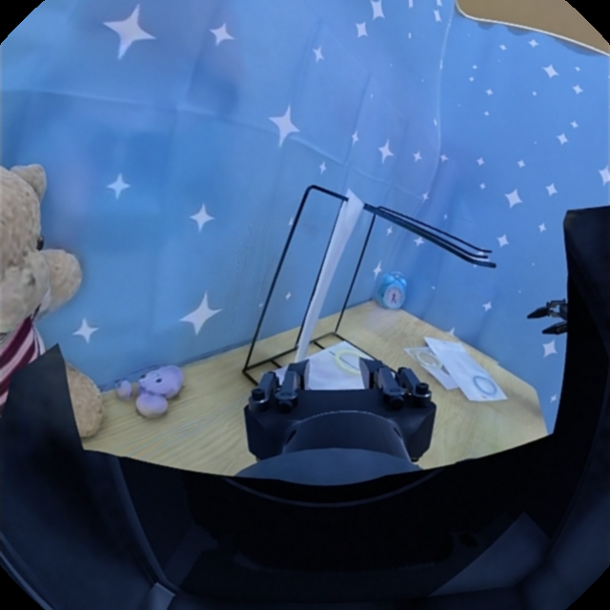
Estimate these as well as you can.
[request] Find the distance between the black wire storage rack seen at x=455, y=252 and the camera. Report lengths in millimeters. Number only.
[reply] 211
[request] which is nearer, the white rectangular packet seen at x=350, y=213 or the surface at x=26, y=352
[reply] surface at x=26, y=352
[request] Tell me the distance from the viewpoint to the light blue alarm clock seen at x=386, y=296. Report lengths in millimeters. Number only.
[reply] 859
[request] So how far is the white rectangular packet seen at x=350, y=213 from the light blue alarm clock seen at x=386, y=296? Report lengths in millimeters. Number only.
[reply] 668
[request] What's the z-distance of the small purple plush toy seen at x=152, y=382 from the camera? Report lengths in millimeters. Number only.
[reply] 298
